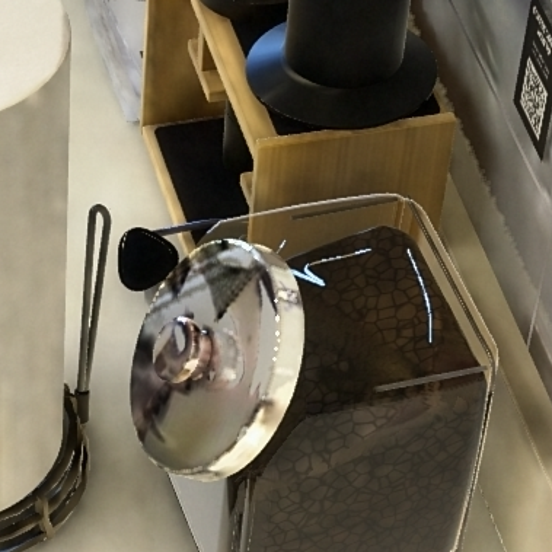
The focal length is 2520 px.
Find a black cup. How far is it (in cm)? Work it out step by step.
Location: (316, 63)
Edge pixels: (246, 65), (436, 65)
Apparent span = 436 - 246 = 190 px
Actual span ≈ 10.7 cm
Distance from the camera = focal length × actual span / apparent span = 2520 × 10.7 / 190 = 141.9 cm
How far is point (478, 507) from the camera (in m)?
1.471
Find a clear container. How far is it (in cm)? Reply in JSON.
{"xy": [380, 377], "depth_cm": 130.2}
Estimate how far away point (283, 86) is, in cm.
139.7
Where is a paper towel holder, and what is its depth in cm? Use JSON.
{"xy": [77, 402], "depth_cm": 148.7}
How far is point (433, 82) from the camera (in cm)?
140.8
